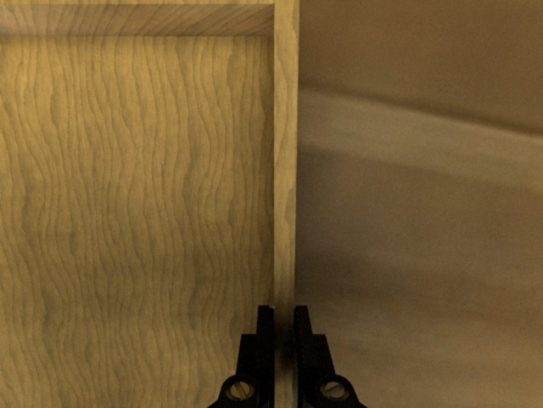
The distance from the camera to point (137, 82) is 0.135m.
The image puts point (204, 309) at a depth of 0.162m.
Seen from the camera, point (310, 235) lies at a depth of 0.173m.
The camera depth at point (493, 76) is 0.153m.
